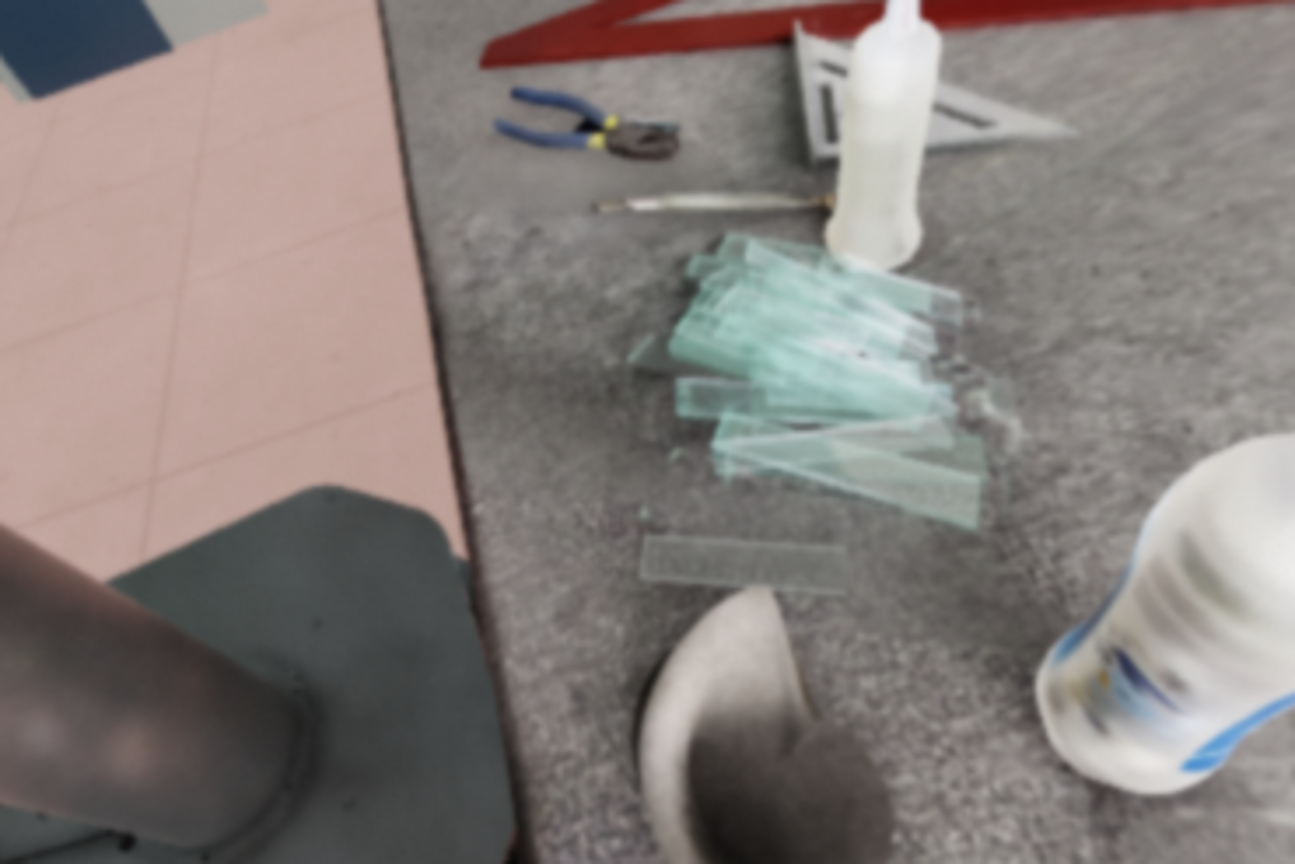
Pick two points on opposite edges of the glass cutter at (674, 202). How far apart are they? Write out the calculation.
Real span ≈ 16.3 cm
Edges: (592, 204), (811, 199)
Apparent span = sqrt((811 - 592)^2 + (204 - 199)^2) = 219 px
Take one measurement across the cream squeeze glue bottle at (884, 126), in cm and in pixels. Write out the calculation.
Real span ≈ 13.9 cm
Edges: (869, 265), (894, 35)
Apparent span = sqrt((894 - 869)^2 + (265 - 35)^2) = 231 px
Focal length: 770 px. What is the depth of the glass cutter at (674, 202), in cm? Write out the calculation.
Distance = focal length * real span / apparent span = 770 * 16.3 / 219 = 57.3 cm
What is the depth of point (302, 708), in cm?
76.9
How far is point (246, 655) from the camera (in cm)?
83.3
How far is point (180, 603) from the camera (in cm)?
89.5
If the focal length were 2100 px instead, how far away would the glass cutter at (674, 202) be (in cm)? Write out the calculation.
Distance = focal length * real span / apparent span = 2100 * 16.3 / 219 = 156.3 cm
